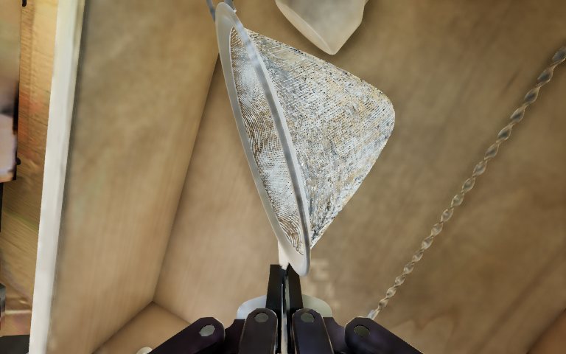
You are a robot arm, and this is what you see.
Operator: What's the as-the-crow-flies distance from the bar spoon @ x=502, y=135 to the silver strainer @ x=288, y=53?
1) 20.0 centimetres
2) 7.6 centimetres
3) 12.4 centimetres
Robot: 3) 12.4 centimetres
Operator: What's the as-the-crow-flies distance from the spot at pixel x=65, y=93 to the spot at pixel x=236, y=273?
1) 7.2 centimetres
2) 15.0 centimetres
Robot: 2) 15.0 centimetres
Operator: What's the as-the-crow-flies distance from the spot at pixel x=466, y=265 to the spot at pixel x=227, y=206?
1) 10.2 centimetres
2) 23.5 centimetres
3) 15.4 centimetres
Robot: 3) 15.4 centimetres
Operator: What's the as-the-crow-flies distance from the spot at pixel x=138, y=94 to the spot at pixel x=43, y=24?
1) 51.4 centimetres
2) 81.6 centimetres
3) 129.4 centimetres
4) 205.2 centimetres
Robot: 3) 129.4 centimetres
